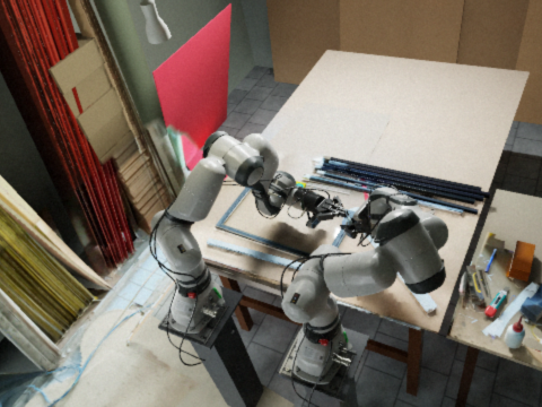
### Depth of the long shiny bar at (350,187) from the viewer?
[A] 3.27 metres
[B] 2.17 metres
B

### Looking at this photo, would you say pixel (203,308) is nearer to the camera than the thin beige board at (350,137)?
[A] No
[B] Yes
B

### Which one is less deep in the scene, pixel (388,252) or the dark blue tape dispenser at (533,305)?
[A] pixel (388,252)
[B] the dark blue tape dispenser at (533,305)
A

### How far away from the viewer does the orange carton at (518,273) sit?
[A] 1.73 metres
[B] 2.69 metres
A

### How far into the scene is the teal utility knife at (494,305), counting from the camera?
[A] 1.68 metres
[B] 0.90 metres
[C] 5.88 metres
[D] 3.14 metres
A

### What's the spatial distance between the orange carton at (518,273) and the thin beige board at (350,137)?
[A] 2.04 metres
[B] 1.03 metres
B

### Can you measure the teal utility knife at (494,305) to the long shiny bar at (350,187)?
[A] 0.31 metres
[B] 0.78 metres
[C] 0.49 metres
[D] 1.23 metres
B

